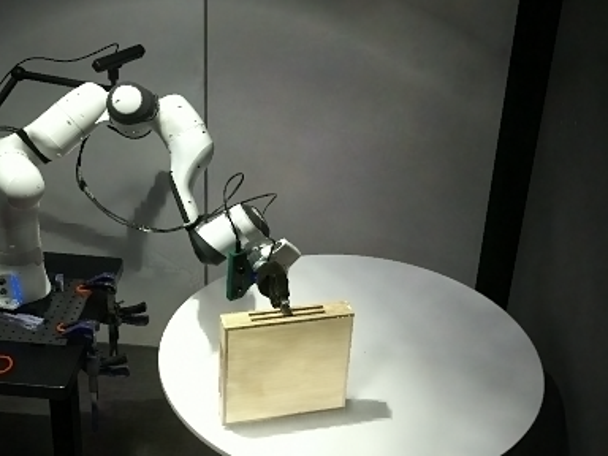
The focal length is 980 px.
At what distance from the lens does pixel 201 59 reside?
3193 millimetres

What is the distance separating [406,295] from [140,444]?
111.6 cm

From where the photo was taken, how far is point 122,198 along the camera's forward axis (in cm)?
346.2

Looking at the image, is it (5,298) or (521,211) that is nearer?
(5,298)

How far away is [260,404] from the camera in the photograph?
2.279 metres

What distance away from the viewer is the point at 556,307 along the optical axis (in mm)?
2781

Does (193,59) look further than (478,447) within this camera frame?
Yes

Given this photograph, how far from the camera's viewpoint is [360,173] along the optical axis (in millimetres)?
3364

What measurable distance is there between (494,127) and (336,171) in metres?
0.553

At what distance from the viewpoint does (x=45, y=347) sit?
2395mm

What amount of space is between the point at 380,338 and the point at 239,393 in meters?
0.534

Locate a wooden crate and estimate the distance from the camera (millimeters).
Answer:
(265, 345), 2196 millimeters

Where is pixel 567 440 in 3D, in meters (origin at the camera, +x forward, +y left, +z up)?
(2.538, -0.684, -0.553)

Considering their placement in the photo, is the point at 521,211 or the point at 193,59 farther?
the point at 521,211

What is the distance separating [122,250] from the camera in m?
3.568

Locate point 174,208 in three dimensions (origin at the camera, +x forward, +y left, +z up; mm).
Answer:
(3469, 459, 70)

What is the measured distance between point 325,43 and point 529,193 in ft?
2.823

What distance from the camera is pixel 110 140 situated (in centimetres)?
335.3
